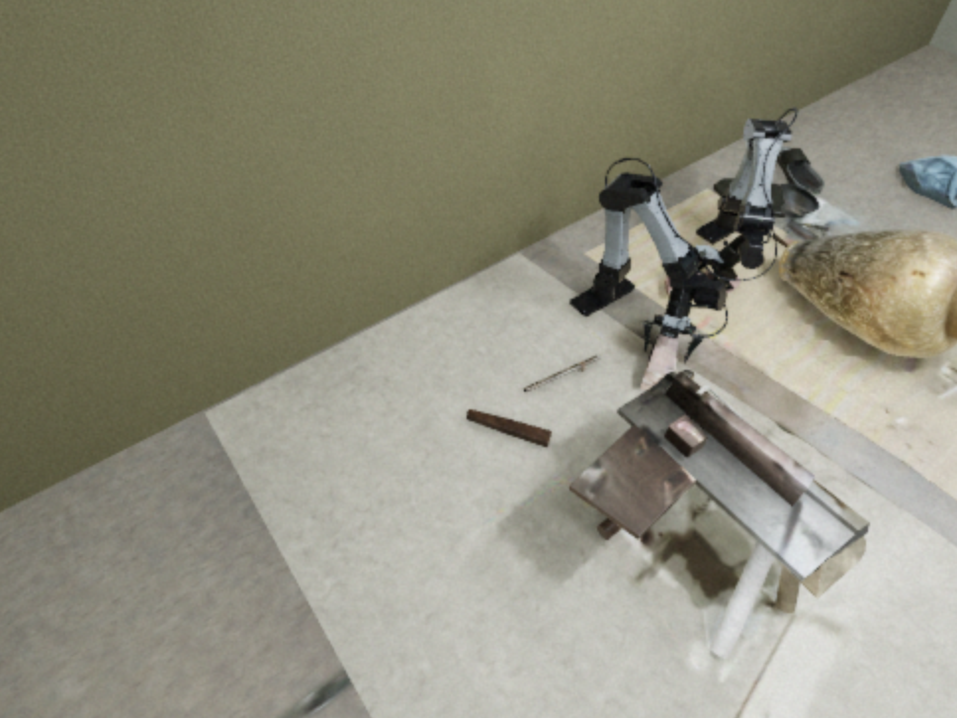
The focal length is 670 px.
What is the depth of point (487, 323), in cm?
194.0
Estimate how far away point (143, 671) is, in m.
1.344
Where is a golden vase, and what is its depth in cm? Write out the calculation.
Position in the image: (867, 293)
Opposite edges: (919, 229), (919, 358)
Size in the image = 358 - 229 = 129 px
True size ~ 31.2 cm
Depth = focal length * true size / size in the image = 670 * 31.2 / 129 = 162.0 cm
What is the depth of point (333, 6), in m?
1.318
